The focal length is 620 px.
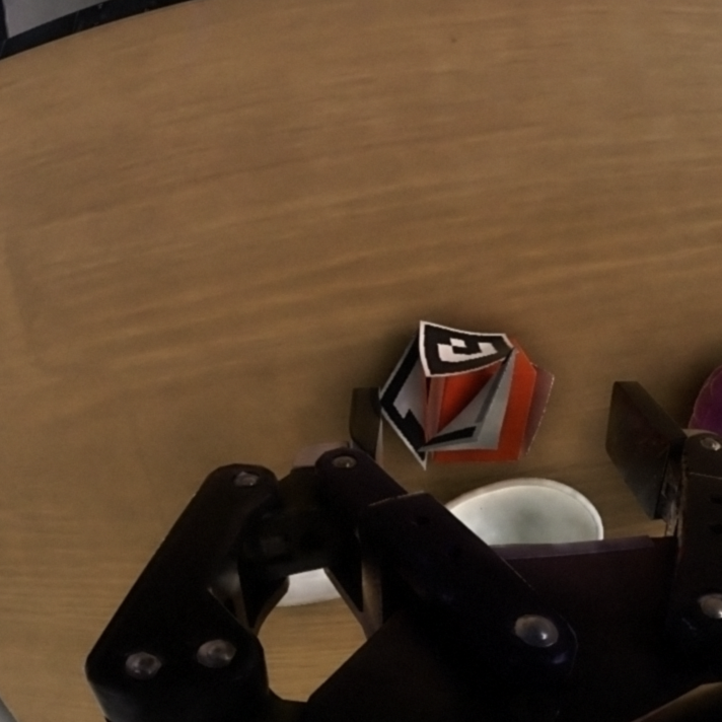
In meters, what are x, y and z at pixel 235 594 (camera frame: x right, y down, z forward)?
(-0.021, 0.039, 0.097)

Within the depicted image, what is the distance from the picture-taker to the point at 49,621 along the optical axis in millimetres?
247

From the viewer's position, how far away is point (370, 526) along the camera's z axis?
0.10m

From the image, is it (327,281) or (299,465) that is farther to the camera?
(327,281)

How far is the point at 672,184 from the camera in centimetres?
17.5

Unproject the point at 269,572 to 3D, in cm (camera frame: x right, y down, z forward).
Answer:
(-1.8, 4.1, 11.5)

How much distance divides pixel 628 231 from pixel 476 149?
0.06m

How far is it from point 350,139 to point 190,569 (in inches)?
5.15

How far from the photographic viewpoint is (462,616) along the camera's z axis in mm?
74

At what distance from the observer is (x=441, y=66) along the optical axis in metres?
0.17

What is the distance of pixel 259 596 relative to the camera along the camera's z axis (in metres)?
0.11

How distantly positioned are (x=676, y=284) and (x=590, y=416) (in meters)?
0.05

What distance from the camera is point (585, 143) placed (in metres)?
0.17

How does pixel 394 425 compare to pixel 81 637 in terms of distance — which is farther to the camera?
pixel 81 637

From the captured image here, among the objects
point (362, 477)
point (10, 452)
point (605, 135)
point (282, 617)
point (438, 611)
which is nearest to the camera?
point (438, 611)

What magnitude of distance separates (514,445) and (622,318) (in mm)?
59

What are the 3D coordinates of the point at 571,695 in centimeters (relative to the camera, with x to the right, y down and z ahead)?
(2.5, 4.1, 6.6)

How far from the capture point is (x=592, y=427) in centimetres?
20.5

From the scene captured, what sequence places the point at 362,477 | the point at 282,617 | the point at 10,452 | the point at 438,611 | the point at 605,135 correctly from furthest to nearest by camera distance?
1. the point at 282,617
2. the point at 10,452
3. the point at 605,135
4. the point at 362,477
5. the point at 438,611

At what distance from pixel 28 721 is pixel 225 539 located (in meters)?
0.31

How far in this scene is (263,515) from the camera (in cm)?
11.0

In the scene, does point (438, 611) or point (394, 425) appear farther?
point (394, 425)

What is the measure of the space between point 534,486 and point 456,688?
131 mm
